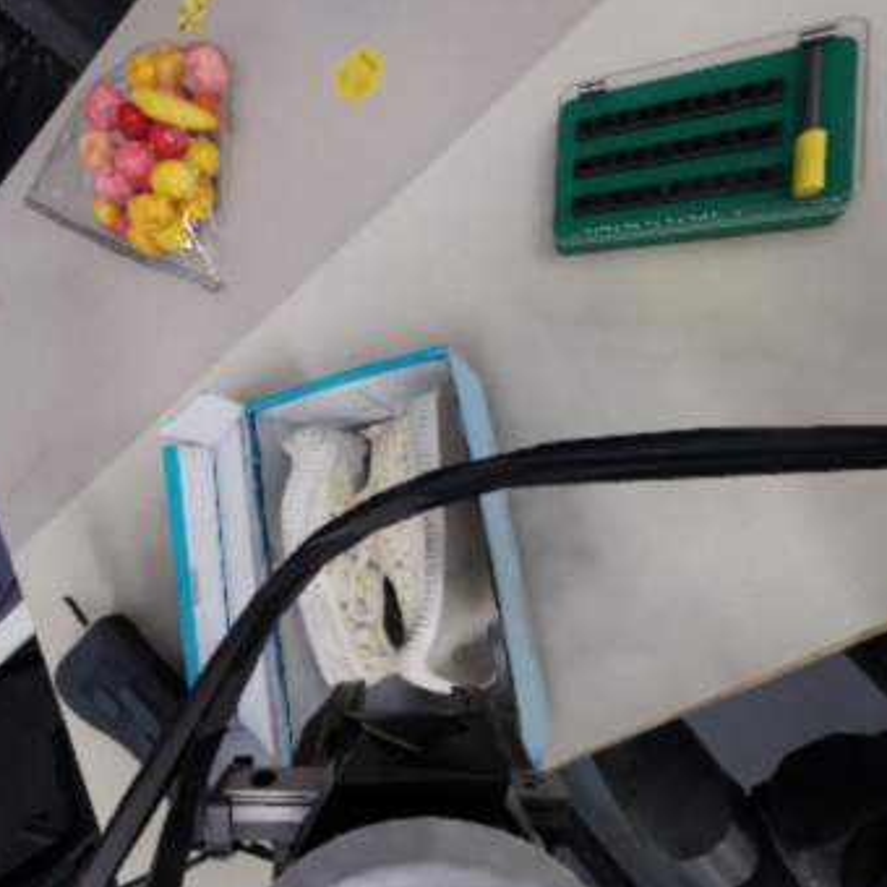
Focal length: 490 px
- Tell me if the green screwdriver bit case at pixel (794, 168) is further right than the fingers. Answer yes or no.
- Yes.
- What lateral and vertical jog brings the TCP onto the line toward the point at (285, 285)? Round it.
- 9 cm left and 25 cm up.
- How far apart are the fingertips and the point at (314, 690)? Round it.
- Around 15 cm.
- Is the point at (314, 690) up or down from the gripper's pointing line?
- Down.
